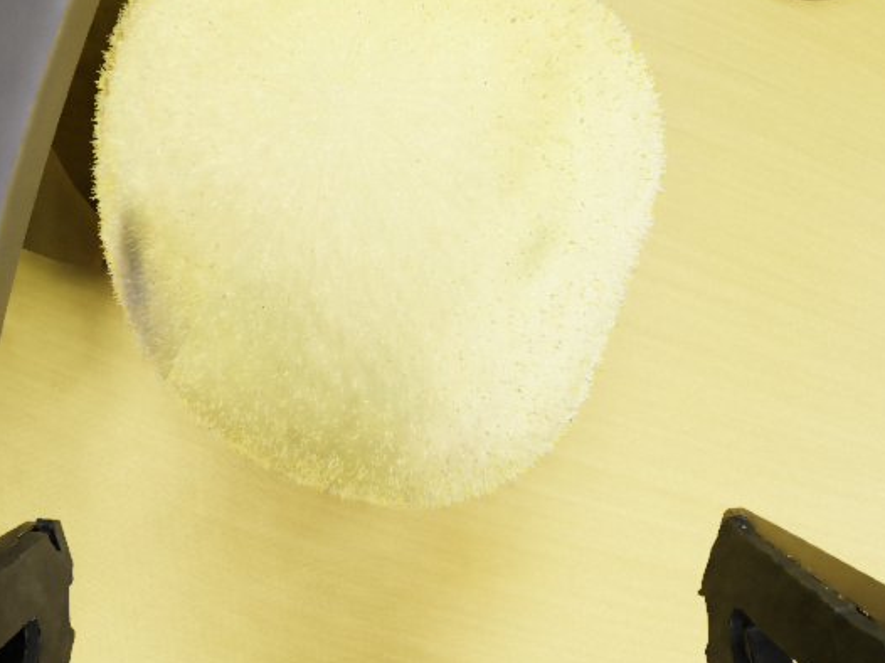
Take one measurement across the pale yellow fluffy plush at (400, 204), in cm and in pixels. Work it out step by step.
Physical size ≈ 16.1 cm
Edges: (96, 100), (630, 284)
Size in pixels = √((630 − 96)² + (284 − 100)²) = 565 px
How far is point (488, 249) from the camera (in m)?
0.18
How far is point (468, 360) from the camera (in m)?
0.18
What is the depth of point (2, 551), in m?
0.08
